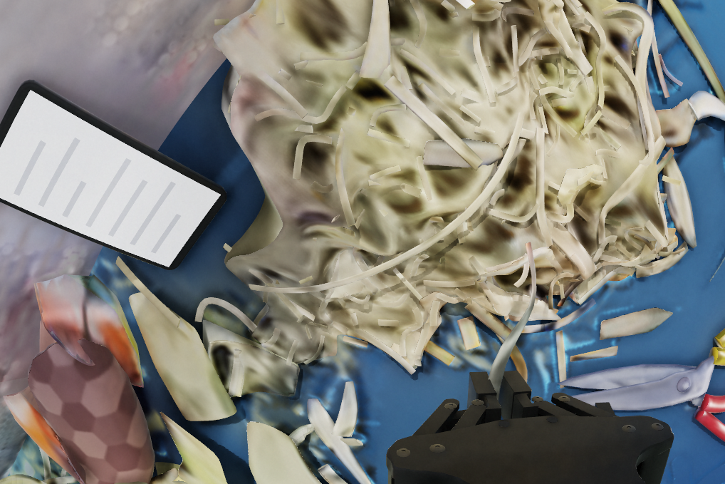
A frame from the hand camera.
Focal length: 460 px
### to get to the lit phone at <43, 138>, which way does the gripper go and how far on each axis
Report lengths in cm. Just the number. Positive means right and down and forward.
[-23.1, -11.2, 2.2]

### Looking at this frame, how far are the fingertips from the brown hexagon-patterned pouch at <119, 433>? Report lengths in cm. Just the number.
24.9

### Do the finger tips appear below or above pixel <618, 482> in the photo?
above

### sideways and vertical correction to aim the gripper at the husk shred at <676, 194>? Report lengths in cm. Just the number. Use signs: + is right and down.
[13.9, -8.0]

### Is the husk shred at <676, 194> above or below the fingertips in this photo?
above

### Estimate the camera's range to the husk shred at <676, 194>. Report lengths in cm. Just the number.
25.0

